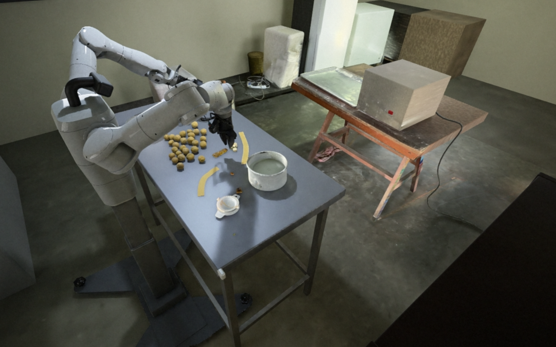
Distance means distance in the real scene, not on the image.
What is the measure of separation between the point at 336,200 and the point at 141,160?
0.939 meters

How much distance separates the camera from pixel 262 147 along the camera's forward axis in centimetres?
148.4

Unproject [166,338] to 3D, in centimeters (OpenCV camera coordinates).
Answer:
(-62.7, 92.7, 159.3)

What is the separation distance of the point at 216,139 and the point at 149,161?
35.1 centimetres

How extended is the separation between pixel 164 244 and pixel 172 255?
0.126 m

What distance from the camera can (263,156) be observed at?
1.323 m

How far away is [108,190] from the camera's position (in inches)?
43.39

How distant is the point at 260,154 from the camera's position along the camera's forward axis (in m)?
1.310

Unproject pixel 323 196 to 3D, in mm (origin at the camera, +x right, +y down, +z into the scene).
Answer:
(193, 100, 1220)

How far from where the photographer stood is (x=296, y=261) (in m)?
1.795

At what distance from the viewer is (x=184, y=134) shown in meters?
1.520

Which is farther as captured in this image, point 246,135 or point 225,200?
point 246,135

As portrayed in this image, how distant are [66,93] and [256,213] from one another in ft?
2.487

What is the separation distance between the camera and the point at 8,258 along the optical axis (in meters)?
1.676

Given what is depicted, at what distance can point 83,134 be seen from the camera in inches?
36.20

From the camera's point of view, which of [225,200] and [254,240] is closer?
[254,240]

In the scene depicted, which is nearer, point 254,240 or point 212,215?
point 254,240
